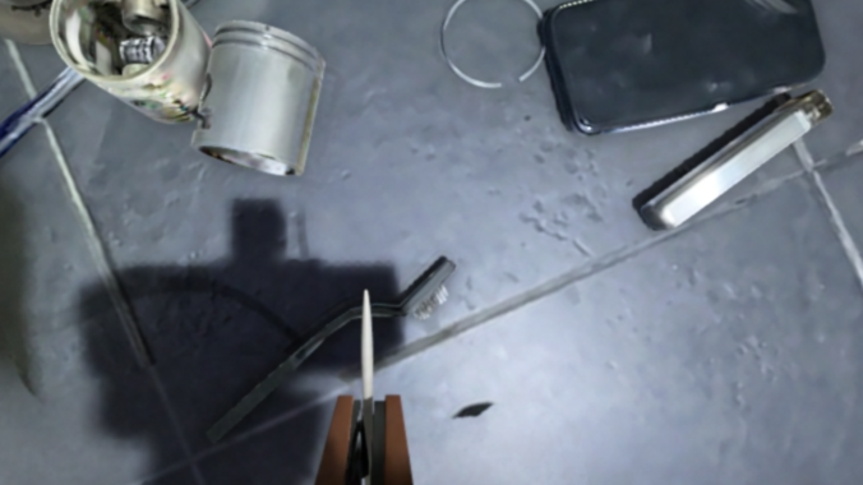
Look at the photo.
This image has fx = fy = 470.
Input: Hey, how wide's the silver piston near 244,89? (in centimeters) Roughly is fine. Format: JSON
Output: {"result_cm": 6}
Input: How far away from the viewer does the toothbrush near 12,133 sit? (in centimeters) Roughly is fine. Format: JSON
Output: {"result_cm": 26}
